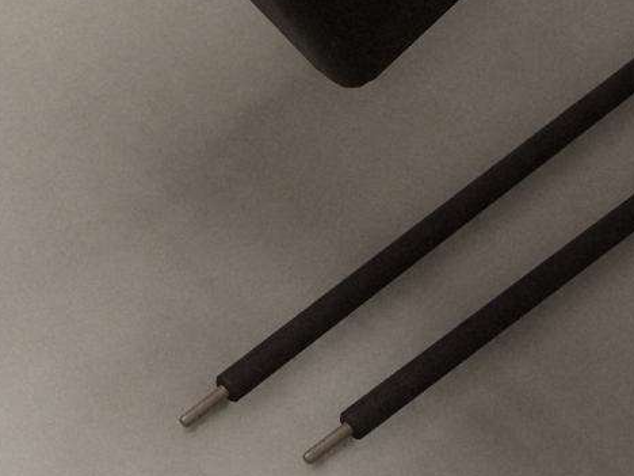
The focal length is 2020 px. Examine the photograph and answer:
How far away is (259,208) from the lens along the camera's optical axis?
162mm

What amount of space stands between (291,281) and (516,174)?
0.020 metres

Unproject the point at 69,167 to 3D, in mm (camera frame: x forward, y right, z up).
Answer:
(167, -20, 6)

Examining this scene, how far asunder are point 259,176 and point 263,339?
0.018 meters

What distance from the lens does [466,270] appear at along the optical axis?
15.4cm

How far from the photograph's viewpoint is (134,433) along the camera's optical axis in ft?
0.482

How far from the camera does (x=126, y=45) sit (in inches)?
6.98

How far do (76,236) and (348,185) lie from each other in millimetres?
22

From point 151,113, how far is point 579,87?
3.6 cm

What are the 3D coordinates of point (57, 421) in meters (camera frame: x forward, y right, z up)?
(0.149, -0.019, -0.013)

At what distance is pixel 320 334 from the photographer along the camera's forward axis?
0.151 meters

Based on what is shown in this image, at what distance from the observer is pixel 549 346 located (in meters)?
0.148

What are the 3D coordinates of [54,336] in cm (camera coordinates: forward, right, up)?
(15.4, -2.0, -0.8)

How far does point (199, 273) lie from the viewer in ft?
0.516

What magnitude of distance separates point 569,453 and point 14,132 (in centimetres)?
5.8

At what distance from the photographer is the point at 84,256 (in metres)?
0.160

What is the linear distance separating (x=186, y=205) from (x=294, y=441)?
0.026m

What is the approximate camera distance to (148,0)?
18.1cm
